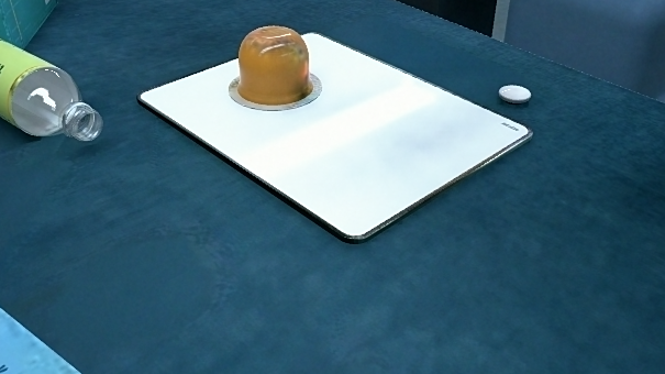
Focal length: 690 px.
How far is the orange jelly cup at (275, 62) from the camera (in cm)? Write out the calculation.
True size ≈ 7.8 cm
Opposite edges: (275, 26), (275, 110)
Size in pixels = 110 − 26 = 84 px
Depth = focal length × true size / size in pixels = 690 × 7.8 / 84 = 64.1 cm
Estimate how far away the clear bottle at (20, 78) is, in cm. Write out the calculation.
True size ≈ 6.0 cm
Opposite edges: (1, 117), (32, 55)
Size in pixels = √((32 − 1)² + (117 − 55)²) = 69 px
Depth = focal length × true size / size in pixels = 690 × 6.0 / 69 = 60.0 cm
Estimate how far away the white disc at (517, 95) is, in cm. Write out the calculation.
True size ≈ 2.9 cm
Opposite edges: (499, 95), (530, 95)
Size in pixels = 530 − 499 = 31 px
Depth = focal length × true size / size in pixels = 690 × 2.9 / 31 = 64.5 cm
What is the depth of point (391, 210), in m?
0.502
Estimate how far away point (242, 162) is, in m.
0.553
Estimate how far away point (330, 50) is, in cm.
72.7
